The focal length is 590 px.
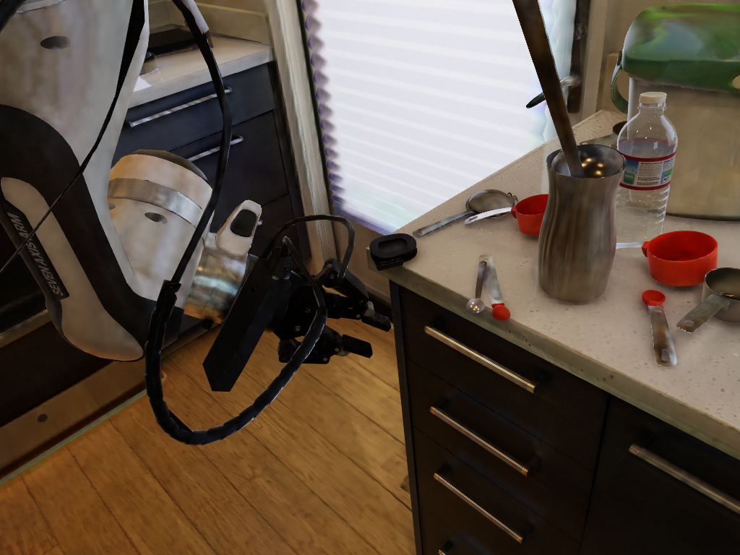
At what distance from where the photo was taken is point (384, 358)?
1.978 metres

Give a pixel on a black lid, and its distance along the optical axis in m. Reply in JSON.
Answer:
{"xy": [386, 258], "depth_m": 0.775}

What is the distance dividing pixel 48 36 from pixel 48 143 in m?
0.053

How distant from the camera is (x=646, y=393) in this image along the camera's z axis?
0.578 m

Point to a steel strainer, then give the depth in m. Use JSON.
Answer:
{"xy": [475, 203], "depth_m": 0.868}

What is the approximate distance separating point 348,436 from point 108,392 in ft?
2.465

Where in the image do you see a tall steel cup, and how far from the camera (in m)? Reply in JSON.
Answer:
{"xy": [587, 270], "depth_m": 0.648}

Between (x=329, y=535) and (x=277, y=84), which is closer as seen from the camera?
(x=329, y=535)

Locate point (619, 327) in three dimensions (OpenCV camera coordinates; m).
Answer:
(0.270, 0.054, 0.642)

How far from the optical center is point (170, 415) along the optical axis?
0.966 ft

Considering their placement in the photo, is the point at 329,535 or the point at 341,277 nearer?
the point at 341,277

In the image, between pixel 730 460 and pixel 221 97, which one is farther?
pixel 730 460

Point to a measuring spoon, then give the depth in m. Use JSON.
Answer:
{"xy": [650, 298], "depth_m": 0.670}

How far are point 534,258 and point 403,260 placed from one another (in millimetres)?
169

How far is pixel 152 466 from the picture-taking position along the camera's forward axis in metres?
1.705

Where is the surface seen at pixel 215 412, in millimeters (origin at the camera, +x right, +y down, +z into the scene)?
(-482, 421, 1854)

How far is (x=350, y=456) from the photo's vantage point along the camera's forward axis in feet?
5.458

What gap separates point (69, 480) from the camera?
66.73 inches

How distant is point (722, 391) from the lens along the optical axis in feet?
1.827

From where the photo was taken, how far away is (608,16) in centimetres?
107.8

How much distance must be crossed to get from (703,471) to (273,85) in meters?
1.696
